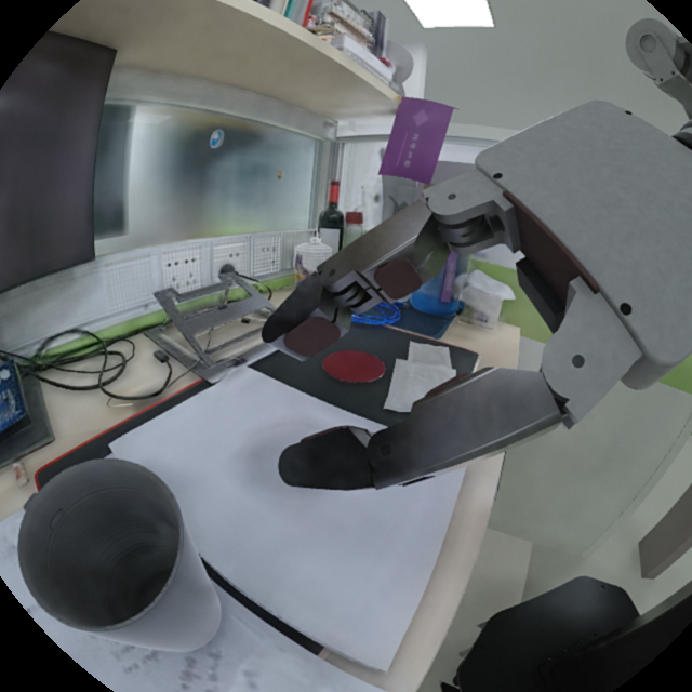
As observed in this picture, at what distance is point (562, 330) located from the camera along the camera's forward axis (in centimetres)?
9.0

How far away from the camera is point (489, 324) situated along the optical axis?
1.914ft

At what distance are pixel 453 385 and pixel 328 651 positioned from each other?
0.560ft

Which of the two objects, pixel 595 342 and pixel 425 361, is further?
pixel 425 361

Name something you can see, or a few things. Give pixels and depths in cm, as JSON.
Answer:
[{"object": "book", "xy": [276, 4], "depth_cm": 22.1}, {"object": "grey metal laptop stand", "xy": [195, 325], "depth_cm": 41.4}, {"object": "white tissue pack", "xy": [487, 307], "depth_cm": 57.3}, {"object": "grey cup", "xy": [134, 547], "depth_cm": 12.1}, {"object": "white box", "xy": [375, 63], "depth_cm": 39.0}]

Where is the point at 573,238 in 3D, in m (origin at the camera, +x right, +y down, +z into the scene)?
(0.095, -0.044, 0.095)

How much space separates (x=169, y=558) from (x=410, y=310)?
0.628 m

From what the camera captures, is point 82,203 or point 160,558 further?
point 82,203

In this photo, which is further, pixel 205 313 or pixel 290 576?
pixel 205 313

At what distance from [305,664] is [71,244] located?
493 mm

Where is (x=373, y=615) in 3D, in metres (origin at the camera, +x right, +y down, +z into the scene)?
(0.014, 0.168, 0.134)

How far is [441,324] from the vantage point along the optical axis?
599 millimetres

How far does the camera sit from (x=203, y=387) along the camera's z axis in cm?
34.1

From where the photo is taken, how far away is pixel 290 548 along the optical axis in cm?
17.6

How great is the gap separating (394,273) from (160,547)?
0.704 feet

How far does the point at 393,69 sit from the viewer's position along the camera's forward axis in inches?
17.31

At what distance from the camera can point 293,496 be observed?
218mm

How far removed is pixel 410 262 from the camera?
0.154m
